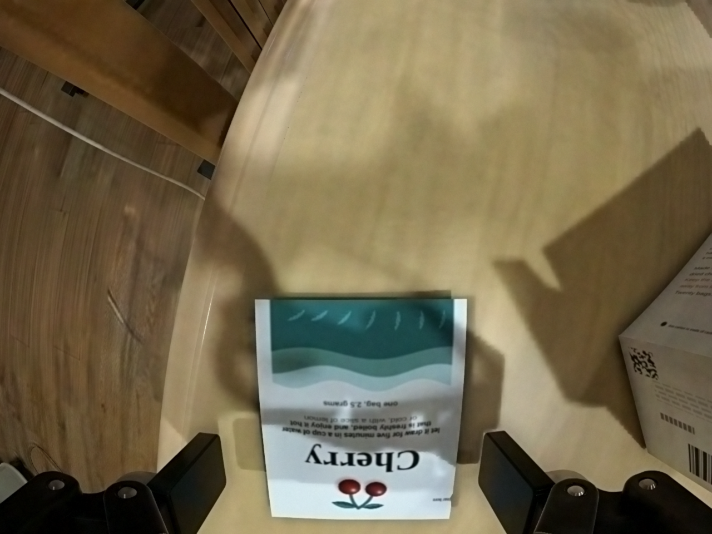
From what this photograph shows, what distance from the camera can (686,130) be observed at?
110mm

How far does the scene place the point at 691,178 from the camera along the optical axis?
10.9 cm

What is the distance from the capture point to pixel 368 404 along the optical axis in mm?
101

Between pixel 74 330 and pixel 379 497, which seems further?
pixel 74 330

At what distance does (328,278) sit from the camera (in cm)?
11.0

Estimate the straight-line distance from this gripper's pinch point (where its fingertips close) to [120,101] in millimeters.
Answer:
174

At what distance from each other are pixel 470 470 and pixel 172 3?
4.860 ft

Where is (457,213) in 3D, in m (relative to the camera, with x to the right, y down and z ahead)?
(0.033, -0.018, 0.110)

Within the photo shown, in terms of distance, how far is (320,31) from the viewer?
112mm

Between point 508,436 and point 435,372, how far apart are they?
0.03m

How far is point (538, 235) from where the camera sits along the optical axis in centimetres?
11.0

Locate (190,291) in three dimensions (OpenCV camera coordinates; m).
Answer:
(-0.058, 0.008, 0.113)

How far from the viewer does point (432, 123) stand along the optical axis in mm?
111

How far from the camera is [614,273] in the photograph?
109 mm

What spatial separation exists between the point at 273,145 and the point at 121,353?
3.458 ft

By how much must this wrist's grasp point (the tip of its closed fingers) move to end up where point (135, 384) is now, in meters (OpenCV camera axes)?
(-0.659, 0.286, 0.747)

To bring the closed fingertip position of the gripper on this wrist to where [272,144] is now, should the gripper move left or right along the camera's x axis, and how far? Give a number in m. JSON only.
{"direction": "left", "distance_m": 0.027}

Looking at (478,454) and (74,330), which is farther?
(74,330)

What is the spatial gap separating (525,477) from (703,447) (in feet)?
0.26

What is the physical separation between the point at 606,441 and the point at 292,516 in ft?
0.43

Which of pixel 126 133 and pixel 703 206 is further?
pixel 126 133

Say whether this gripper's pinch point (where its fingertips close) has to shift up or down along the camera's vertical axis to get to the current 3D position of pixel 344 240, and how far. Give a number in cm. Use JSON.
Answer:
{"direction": "up", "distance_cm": 7.2}

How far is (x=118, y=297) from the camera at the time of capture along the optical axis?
0.87 meters

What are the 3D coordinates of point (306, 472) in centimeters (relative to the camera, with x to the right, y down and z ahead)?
(-1.7, 7.0, 10.4)

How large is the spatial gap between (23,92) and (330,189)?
1.81 metres
